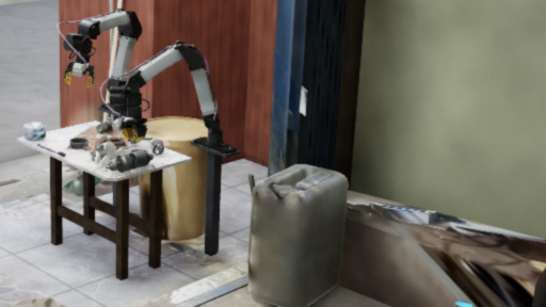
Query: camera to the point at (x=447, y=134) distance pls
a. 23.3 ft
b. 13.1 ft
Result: b.
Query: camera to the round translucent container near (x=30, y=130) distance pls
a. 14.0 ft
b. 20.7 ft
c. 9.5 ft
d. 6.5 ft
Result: a.
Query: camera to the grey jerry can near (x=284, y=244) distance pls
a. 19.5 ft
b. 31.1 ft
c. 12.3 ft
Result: c.
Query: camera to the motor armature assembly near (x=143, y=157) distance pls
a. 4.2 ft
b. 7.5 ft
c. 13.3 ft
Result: c.
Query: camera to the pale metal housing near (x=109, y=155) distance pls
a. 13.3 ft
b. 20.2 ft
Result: a.
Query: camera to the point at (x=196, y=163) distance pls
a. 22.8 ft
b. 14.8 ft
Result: b.
